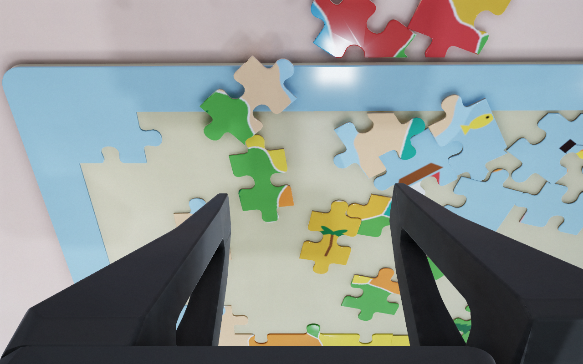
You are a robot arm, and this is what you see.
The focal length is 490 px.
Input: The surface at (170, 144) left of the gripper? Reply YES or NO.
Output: YES.
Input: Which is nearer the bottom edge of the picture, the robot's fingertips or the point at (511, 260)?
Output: The point at (511, 260).
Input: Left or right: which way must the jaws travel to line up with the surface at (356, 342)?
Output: Right.
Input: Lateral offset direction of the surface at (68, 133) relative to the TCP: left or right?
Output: Left.
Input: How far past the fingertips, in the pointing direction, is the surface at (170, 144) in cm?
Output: 4.1 cm.
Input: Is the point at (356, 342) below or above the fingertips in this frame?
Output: Below.
